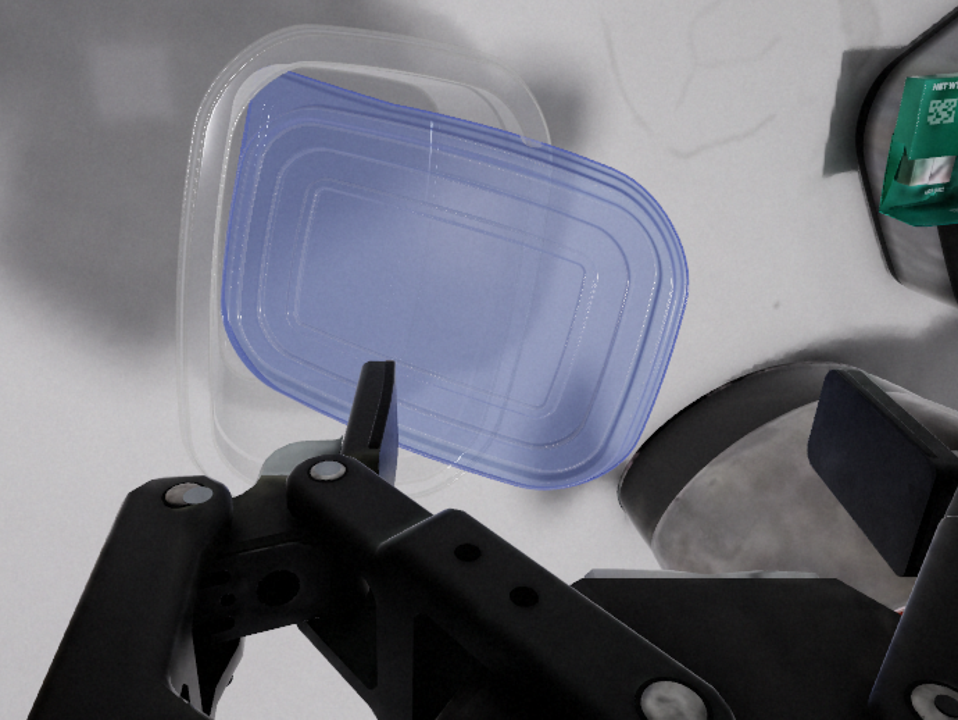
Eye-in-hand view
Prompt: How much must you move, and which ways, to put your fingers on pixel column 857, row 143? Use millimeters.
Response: right by 167 mm, up by 10 mm, forward by 227 mm

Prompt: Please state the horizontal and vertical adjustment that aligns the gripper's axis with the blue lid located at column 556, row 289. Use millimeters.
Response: right by 3 mm, down by 11 mm

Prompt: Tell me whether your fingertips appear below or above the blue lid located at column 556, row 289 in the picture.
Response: below

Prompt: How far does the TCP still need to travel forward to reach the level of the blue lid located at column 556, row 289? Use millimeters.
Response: around 86 mm

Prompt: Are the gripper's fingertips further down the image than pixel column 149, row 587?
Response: no

